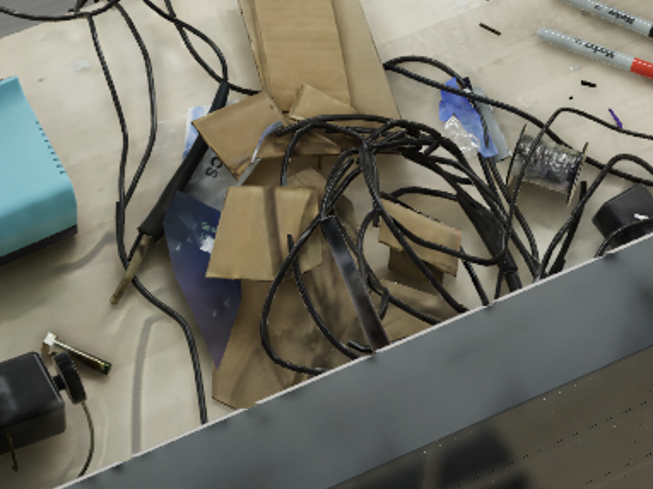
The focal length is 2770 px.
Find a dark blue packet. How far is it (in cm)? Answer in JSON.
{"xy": [223, 300], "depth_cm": 218.8}
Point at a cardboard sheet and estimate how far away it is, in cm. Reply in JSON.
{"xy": [303, 31], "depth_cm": 230.6}
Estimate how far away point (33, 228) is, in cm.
216.7
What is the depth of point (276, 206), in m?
2.18
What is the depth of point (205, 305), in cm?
218.5
